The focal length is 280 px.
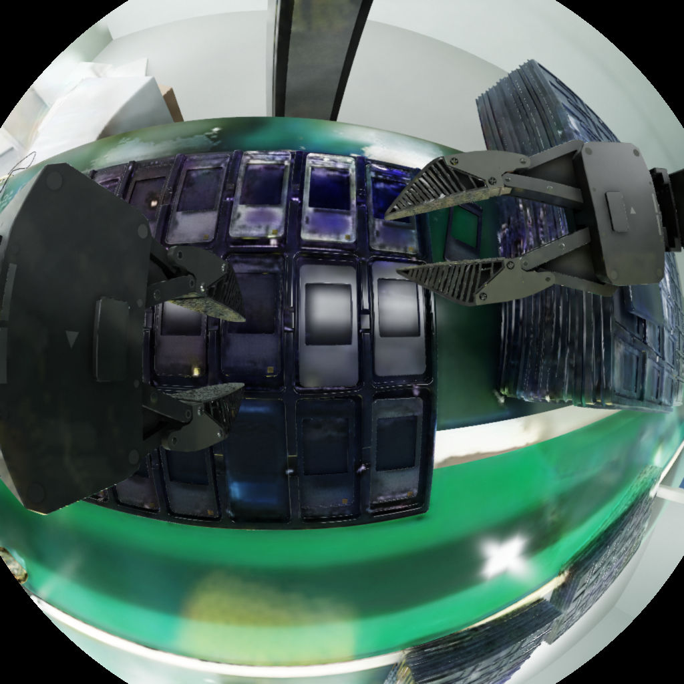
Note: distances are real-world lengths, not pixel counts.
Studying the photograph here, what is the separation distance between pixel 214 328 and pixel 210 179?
15.8 centimetres

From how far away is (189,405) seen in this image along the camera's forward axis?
0.114 metres

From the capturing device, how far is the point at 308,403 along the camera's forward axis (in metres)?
0.235

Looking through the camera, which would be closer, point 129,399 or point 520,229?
point 129,399

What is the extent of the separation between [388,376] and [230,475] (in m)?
0.175

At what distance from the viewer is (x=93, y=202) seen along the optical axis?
43 millimetres

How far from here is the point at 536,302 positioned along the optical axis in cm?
26.4

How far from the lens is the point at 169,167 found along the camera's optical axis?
0.716 ft

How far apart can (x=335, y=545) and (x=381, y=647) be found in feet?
0.976

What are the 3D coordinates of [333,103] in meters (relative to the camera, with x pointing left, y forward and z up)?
(0.018, 0.432, 0.499)

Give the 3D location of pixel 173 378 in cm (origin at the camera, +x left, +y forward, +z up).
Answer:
(15.1, 21.7, -3.3)

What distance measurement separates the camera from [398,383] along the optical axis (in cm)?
25.4

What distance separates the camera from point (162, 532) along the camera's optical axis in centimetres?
22.7

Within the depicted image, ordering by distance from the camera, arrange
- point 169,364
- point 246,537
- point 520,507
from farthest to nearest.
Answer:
point 520,507
point 246,537
point 169,364

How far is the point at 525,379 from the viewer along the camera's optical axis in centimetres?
26.3

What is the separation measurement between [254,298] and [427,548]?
1.221ft

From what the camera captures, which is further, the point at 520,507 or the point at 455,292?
the point at 520,507
